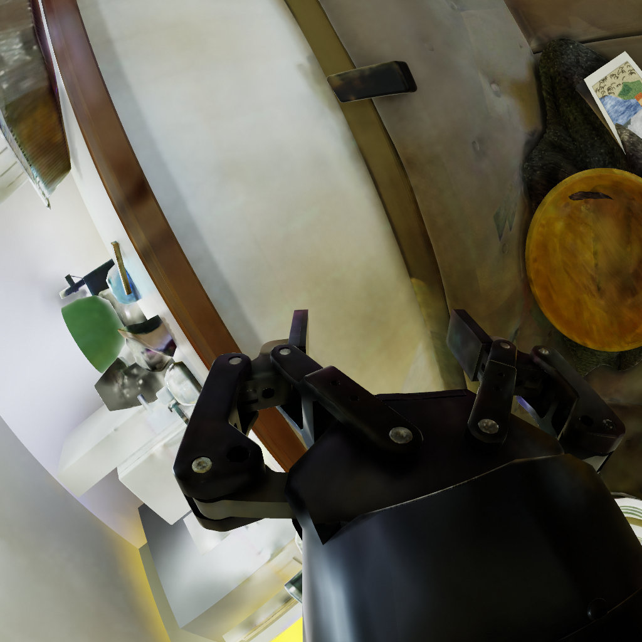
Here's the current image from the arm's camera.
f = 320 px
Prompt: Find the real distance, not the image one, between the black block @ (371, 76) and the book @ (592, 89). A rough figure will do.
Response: About 34 centimeters.

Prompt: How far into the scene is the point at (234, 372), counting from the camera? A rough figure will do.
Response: About 11 centimeters.

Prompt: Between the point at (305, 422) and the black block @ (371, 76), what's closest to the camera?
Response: The point at (305, 422).

